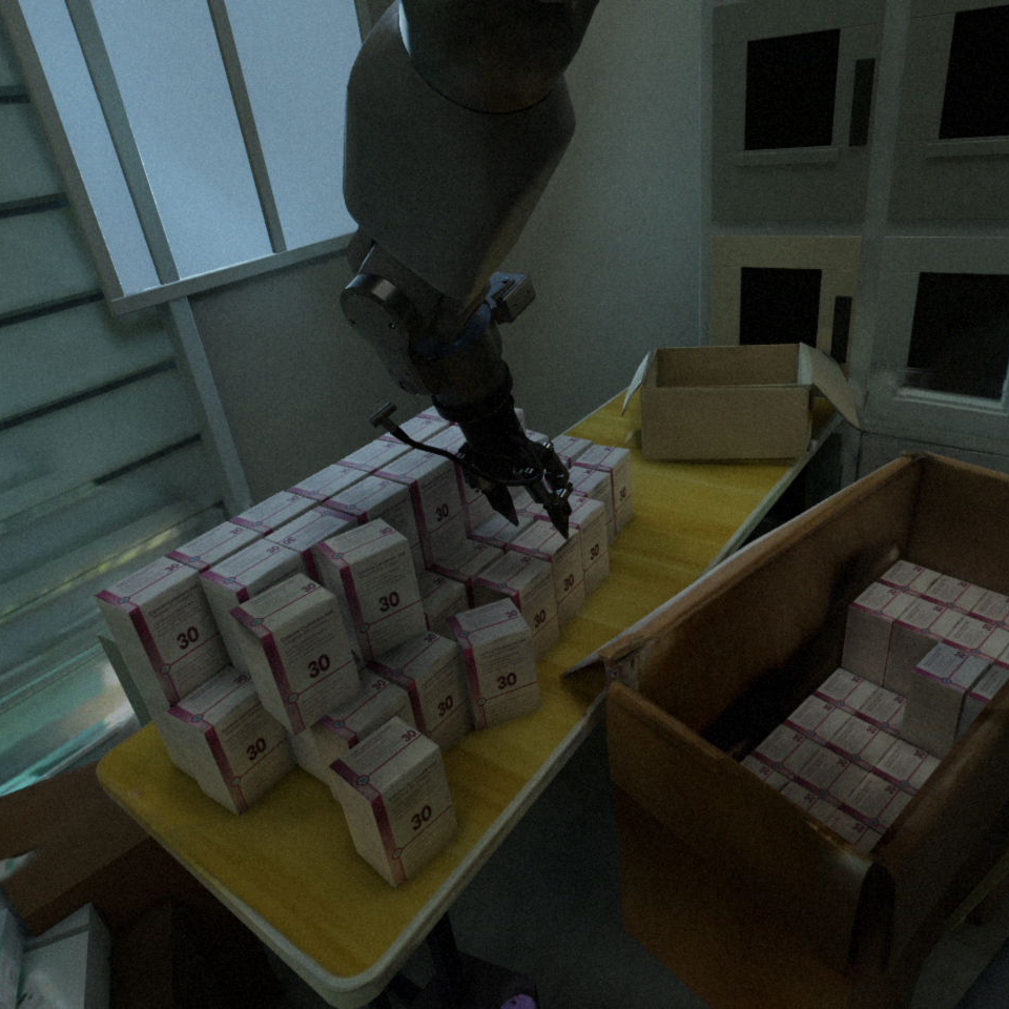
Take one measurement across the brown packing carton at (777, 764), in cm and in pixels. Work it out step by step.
Physical size ≈ 62.4 cm
Edges: (652, 955), (974, 465)
Apparent size = √((974 − 652)² + (955 − 465)²) = 586 px
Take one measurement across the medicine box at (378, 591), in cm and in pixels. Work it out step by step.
Physical size ≈ 10.5 cm
Edges: (352, 529), (400, 644)
Apparent size = √((400 − 352)² + (644 − 529)²) = 125 px
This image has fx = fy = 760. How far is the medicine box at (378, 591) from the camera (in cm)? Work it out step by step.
Distance = focal length × physical size ÷ apparent size = 760 × 10.5 ÷ 125 = 63.8 cm
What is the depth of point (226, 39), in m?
1.377
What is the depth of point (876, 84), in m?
1.013
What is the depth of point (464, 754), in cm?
65.4
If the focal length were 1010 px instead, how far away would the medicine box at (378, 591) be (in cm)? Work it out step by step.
Distance = focal length × physical size ÷ apparent size = 1010 × 10.5 ÷ 125 = 84.8 cm
